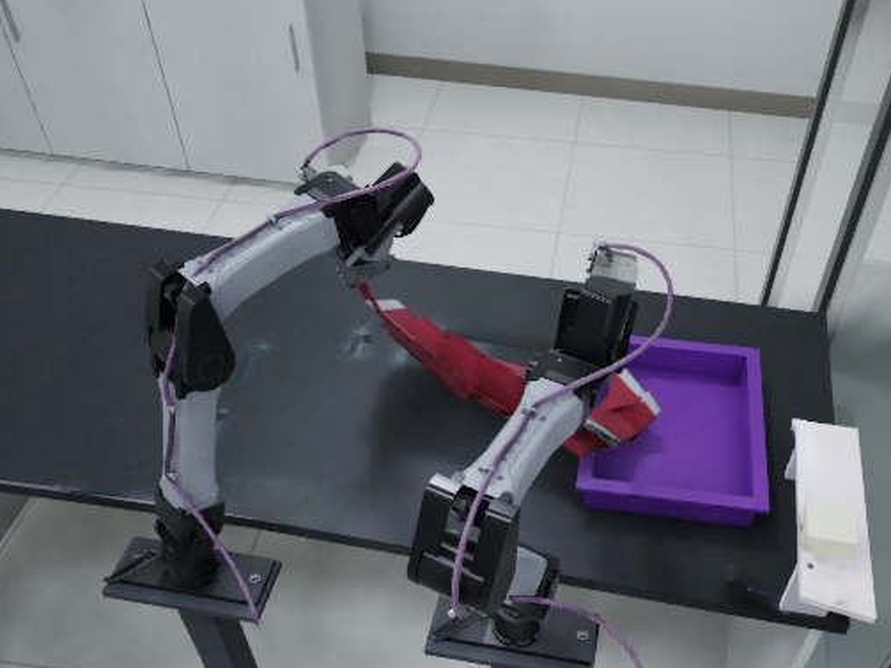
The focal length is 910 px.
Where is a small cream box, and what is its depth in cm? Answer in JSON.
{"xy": [821, 530], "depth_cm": 118.3}
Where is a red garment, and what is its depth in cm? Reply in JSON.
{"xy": [431, 348], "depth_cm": 146.7}
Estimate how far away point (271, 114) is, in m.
3.032
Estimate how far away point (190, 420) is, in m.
1.084
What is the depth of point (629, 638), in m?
2.064
